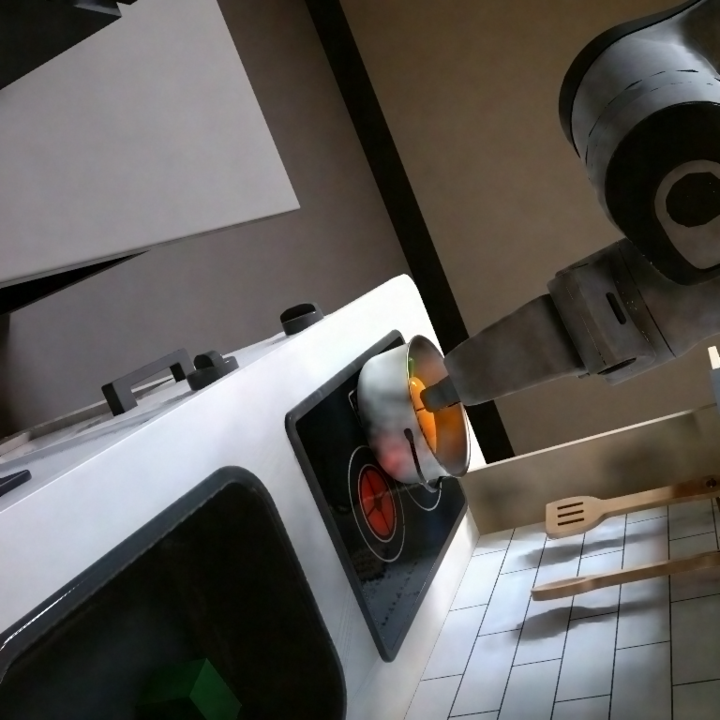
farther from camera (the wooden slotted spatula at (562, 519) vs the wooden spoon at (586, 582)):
the wooden slotted spatula
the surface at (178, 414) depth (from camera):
46.5 cm
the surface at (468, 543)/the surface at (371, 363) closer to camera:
the surface at (371, 363)
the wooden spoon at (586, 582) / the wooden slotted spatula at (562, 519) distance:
12.4 cm
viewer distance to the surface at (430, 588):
69.9 cm
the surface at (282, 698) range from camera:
52.3 cm
